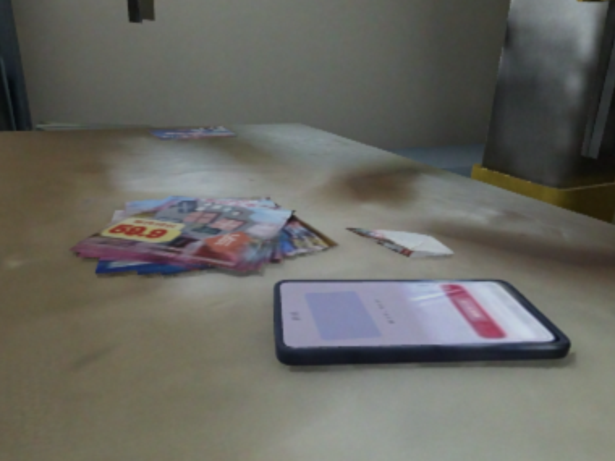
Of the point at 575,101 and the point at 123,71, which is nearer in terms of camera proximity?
the point at 575,101

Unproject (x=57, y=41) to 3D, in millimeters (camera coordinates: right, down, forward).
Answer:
(-911, -689, 1693)

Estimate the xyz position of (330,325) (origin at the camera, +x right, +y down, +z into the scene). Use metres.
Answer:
(0.013, 0.053, 0.249)

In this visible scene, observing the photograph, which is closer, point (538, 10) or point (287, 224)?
point (287, 224)

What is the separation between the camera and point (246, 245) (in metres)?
0.360

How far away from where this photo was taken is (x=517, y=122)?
2.084ft

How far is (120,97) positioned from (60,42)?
0.877 feet

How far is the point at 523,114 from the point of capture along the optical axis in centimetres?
62.5

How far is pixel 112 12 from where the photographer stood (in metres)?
1.741

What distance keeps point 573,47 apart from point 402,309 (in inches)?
18.75

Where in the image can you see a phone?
(416, 306)

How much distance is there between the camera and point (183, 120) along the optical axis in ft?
6.537

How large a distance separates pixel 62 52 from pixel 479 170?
1.649 metres

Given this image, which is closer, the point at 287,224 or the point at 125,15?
the point at 287,224

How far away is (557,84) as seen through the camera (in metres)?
0.576

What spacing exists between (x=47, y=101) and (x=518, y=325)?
6.303ft

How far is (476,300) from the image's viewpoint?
0.283 meters

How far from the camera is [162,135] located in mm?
810
